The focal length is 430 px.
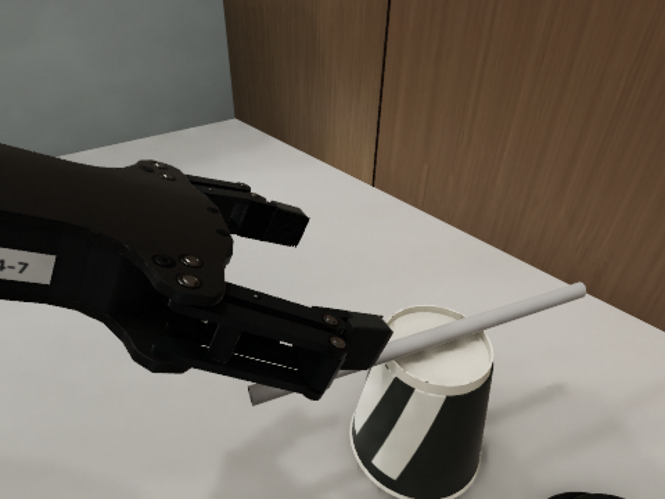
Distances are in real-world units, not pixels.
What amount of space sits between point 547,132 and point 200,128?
0.59 meters

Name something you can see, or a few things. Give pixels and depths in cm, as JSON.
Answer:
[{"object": "white straw", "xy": [488, 318], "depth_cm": 23.9}]

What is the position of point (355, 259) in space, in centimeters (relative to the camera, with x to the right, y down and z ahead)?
(2.4, 1.1, 45.2)

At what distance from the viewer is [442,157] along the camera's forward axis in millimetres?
493

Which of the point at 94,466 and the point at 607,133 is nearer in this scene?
the point at 94,466

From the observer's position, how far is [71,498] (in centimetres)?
24.6

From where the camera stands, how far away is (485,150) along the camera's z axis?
44.9 centimetres

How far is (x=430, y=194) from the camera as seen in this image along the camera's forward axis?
0.53 metres

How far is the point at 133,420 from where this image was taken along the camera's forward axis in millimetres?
289

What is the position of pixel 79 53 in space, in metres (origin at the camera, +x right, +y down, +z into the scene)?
(-0.371, -0.288, 0.617)

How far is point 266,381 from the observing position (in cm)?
11.7

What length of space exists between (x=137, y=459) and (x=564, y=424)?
0.28 metres

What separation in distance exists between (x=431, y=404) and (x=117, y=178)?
17.4cm

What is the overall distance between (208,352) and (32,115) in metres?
0.68

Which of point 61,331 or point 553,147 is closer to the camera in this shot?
point 61,331

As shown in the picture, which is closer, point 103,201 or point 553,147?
point 103,201

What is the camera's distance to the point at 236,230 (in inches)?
7.47

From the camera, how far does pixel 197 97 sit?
2.502ft
